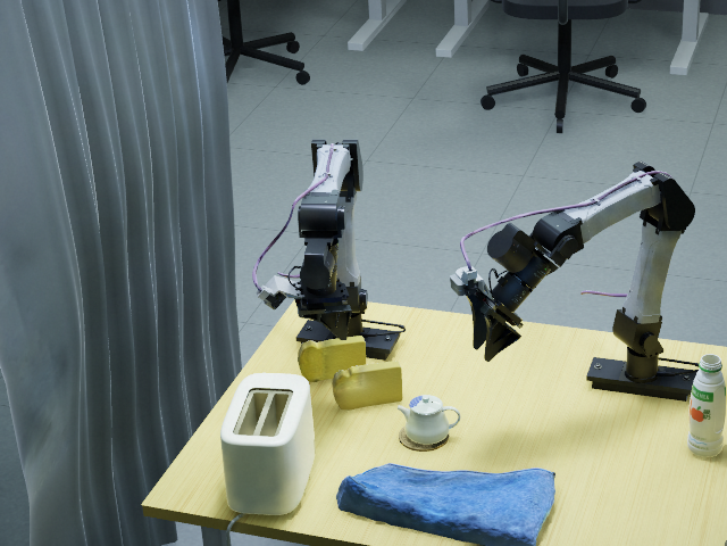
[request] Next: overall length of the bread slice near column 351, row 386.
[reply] 0.5 ft
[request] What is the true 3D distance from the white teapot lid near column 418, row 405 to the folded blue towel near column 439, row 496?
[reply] 0.8 ft
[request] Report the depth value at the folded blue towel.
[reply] 9.2 ft
